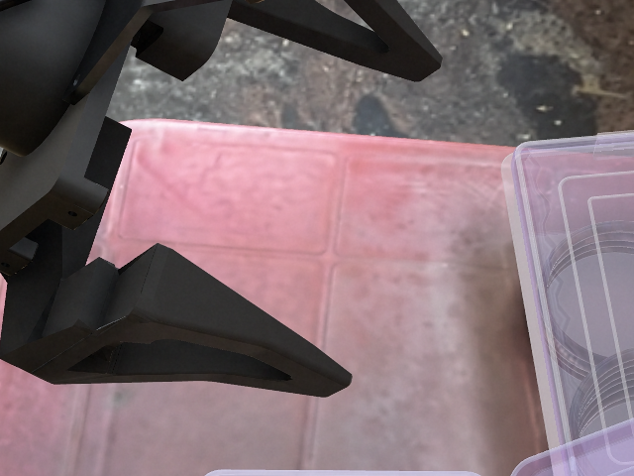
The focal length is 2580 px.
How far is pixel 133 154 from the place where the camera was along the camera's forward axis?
1.02m

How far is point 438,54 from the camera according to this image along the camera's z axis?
730 millimetres

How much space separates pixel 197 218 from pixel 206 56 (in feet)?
1.11

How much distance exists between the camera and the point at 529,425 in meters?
0.95

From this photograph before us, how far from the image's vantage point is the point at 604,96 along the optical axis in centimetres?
160.6

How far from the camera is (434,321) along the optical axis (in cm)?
97.3

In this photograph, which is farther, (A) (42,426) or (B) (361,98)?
(B) (361,98)

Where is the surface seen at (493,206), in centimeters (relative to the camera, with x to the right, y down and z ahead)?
(6.9, -1.2, 100.2)

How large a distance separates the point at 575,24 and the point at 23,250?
100.7 cm

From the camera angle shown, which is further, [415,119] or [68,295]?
[415,119]

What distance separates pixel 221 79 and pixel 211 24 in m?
0.95

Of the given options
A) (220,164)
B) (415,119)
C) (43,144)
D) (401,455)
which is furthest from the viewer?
(415,119)

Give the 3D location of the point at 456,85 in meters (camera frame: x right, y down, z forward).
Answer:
(0.087, -0.095, 1.613)

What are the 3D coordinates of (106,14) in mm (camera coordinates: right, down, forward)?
(-53, -56, 651)

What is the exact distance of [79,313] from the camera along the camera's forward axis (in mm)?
647

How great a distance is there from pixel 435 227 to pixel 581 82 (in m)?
0.63

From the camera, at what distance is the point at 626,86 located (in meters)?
1.61

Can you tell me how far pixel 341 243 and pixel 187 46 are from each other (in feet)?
1.11

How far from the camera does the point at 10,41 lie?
64.7 centimetres

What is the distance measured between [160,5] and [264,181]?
393 millimetres

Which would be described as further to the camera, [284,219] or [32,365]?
[284,219]

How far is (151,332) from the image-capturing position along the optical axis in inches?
25.32

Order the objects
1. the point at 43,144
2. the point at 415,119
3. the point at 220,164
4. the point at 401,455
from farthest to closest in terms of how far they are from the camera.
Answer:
the point at 415,119 > the point at 220,164 > the point at 401,455 > the point at 43,144
